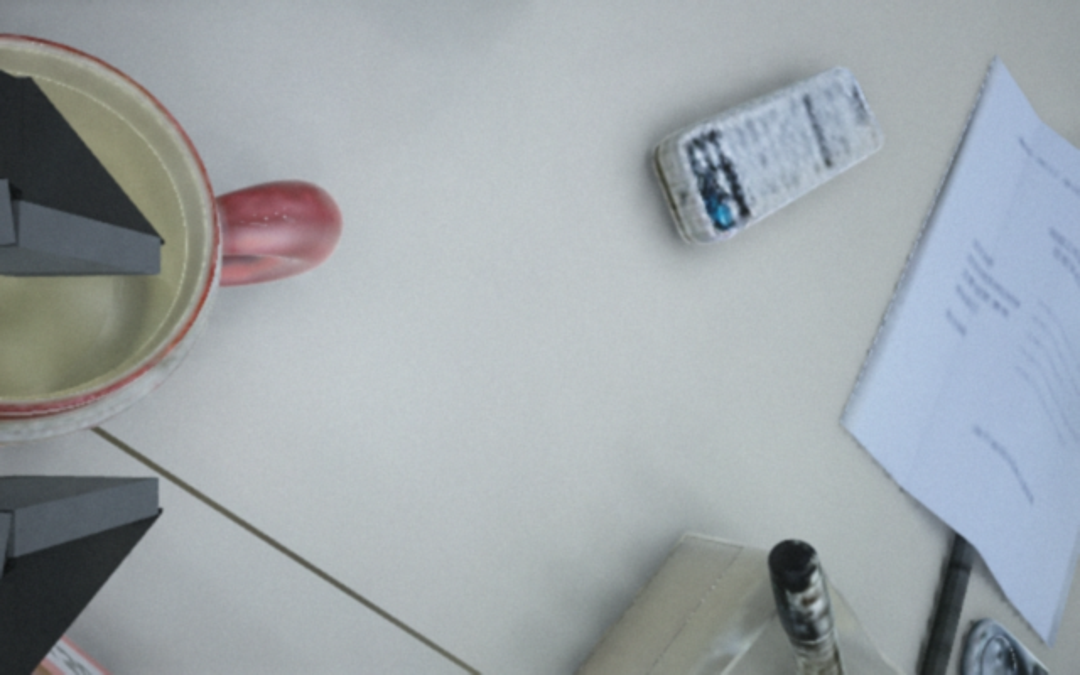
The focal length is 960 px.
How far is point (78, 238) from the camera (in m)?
0.135
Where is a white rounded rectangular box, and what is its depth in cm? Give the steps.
Location: (707, 179)
Edge pixels: (745, 103), (789, 202)
Apparent size = √((789 − 745)² + (202 − 103)²) = 108 px
Physical size ≈ 5.0 cm
Depth = focal length × physical size / apparent size = 960 × 5.0 / 108 = 44.4 cm
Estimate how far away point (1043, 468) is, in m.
0.574
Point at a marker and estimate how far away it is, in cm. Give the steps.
Location: (807, 603)
Edge pixels: (778, 616), (831, 603)
Apparent size = √((831 − 778)² + (616 − 603)²) = 55 px
Physical size ≈ 1.9 cm
Depth = focal length × physical size / apparent size = 960 × 1.9 / 55 = 33.2 cm
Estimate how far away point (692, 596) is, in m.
0.378
